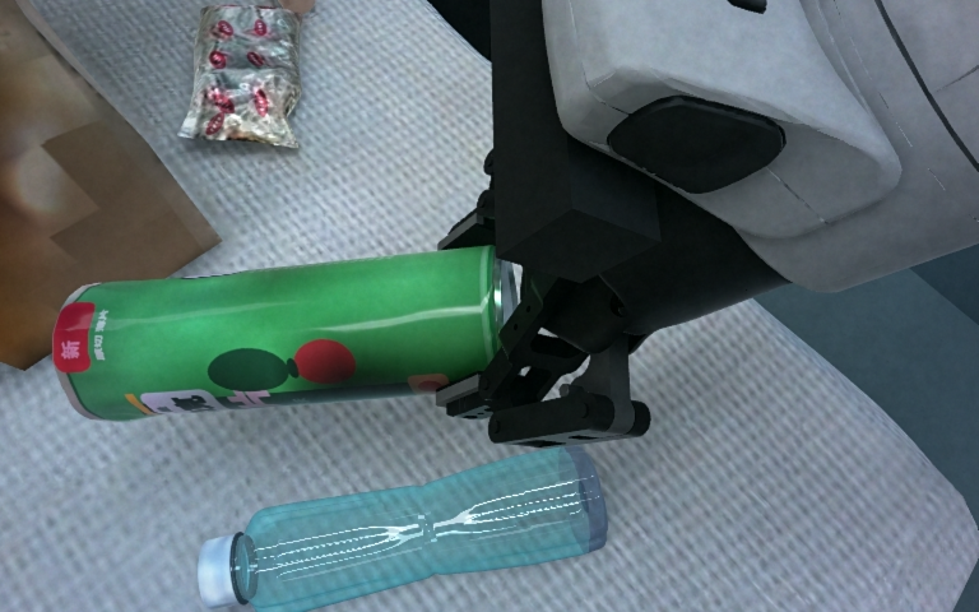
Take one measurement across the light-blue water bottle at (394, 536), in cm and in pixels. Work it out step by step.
Physical size ≈ 20.9 cm
Edge pixels: (230, 570), (602, 494)
Apparent size = √((602 - 230)² + (570 - 494)²) = 380 px
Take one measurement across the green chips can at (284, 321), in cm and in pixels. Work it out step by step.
Physical size ≈ 6.5 cm
Edge pixels: (279, 266), (292, 405)
Apparent size = √((292 - 279)² + (405 - 266)²) = 140 px
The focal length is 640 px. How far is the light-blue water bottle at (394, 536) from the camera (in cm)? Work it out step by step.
Depth = focal length · physical size / apparent size = 640 · 20.9 / 380 = 35.2 cm
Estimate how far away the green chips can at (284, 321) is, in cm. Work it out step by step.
Depth = focal length · physical size / apparent size = 640 · 6.5 / 140 = 29.7 cm
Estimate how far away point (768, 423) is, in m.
0.453
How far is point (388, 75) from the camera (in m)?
0.560
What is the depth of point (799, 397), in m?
0.462
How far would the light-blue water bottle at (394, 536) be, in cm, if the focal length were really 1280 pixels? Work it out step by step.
Depth = focal length · physical size / apparent size = 1280 · 20.9 / 380 = 70.4 cm
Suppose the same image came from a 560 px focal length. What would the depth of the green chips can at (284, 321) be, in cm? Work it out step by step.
Depth = focal length · physical size / apparent size = 560 · 6.5 / 140 = 26.0 cm
